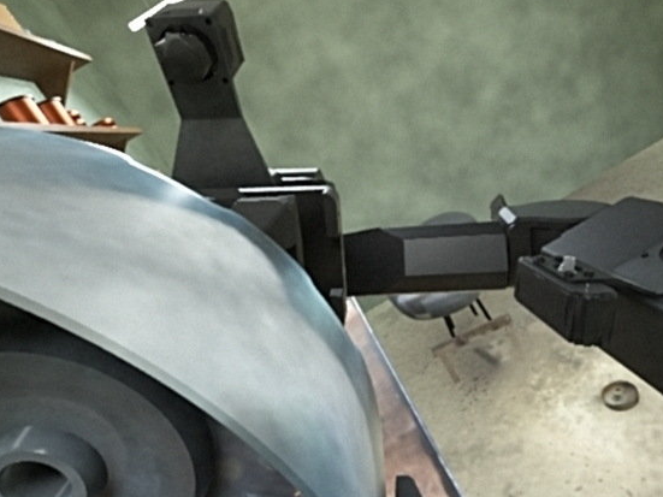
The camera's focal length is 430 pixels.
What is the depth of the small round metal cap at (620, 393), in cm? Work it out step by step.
Real span ~ 12.6 cm
Opposite edges: (620, 380), (620, 411)
Apparent span = 411 - 380 = 31 px
Depth = focal length * real span / apparent span = 430 * 12.6 / 31 = 174.8 cm
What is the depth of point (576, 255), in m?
0.402
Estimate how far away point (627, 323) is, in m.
0.350
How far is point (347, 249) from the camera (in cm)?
57.0
